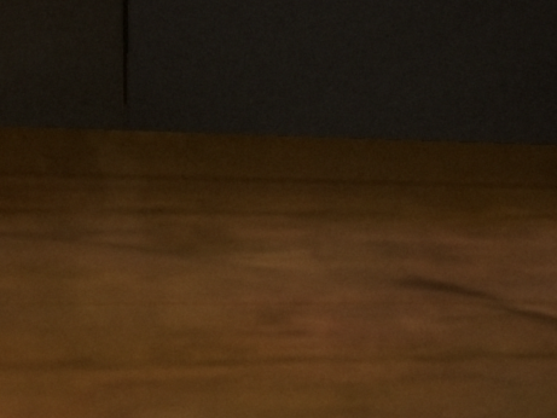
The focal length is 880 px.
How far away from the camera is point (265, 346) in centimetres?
71.9

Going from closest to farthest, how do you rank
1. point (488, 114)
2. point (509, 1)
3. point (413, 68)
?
point (509, 1)
point (413, 68)
point (488, 114)

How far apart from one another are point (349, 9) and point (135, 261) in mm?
294

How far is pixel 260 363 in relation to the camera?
0.711 m

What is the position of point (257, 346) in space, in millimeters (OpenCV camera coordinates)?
(-17, 112, 718)

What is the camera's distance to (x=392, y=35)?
592mm

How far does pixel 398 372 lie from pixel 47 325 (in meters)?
0.285

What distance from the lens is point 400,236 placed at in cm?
79.1

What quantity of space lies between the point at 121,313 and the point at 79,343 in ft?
0.135

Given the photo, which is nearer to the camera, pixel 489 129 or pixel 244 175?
pixel 489 129

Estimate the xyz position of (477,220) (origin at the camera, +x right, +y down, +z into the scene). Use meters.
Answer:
(0.184, 0.011, 0.812)

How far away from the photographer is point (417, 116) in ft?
2.226

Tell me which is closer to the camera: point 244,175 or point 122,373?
point 122,373

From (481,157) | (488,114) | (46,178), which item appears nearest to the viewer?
(488,114)

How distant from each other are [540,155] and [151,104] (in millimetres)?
414

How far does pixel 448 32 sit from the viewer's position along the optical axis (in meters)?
0.593

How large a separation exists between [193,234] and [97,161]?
0.110m

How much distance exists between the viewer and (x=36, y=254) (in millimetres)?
727

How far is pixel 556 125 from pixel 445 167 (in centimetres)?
15.1

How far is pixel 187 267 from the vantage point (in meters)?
0.742

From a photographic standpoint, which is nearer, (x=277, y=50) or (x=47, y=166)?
(x=277, y=50)

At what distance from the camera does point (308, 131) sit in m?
0.686

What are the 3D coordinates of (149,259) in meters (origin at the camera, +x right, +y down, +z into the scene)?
(-0.108, 0.042, 0.741)
